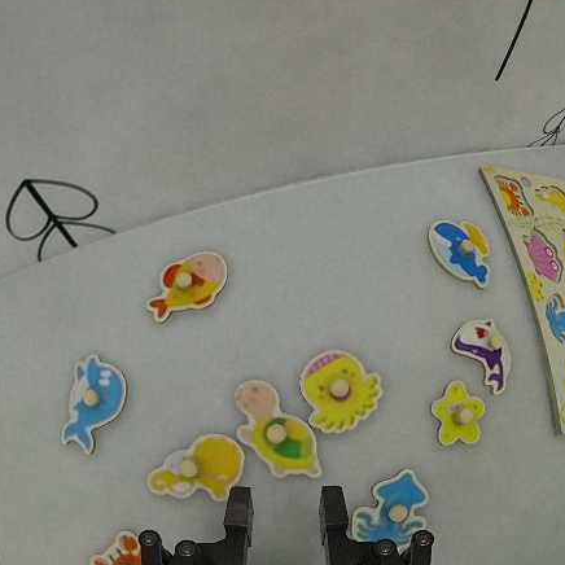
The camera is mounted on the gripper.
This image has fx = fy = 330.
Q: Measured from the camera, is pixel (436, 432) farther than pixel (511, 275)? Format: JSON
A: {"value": false}
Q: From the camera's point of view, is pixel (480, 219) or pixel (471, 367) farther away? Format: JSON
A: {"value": "pixel (480, 219)"}
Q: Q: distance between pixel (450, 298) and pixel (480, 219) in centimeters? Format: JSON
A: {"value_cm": 10.6}
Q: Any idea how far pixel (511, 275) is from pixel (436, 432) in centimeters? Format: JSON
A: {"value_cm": 16.8}
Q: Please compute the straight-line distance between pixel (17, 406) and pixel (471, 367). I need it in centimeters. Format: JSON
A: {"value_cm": 37.3}
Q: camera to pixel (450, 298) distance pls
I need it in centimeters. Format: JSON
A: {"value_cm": 24.8}
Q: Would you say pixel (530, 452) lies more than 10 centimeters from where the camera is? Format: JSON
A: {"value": true}
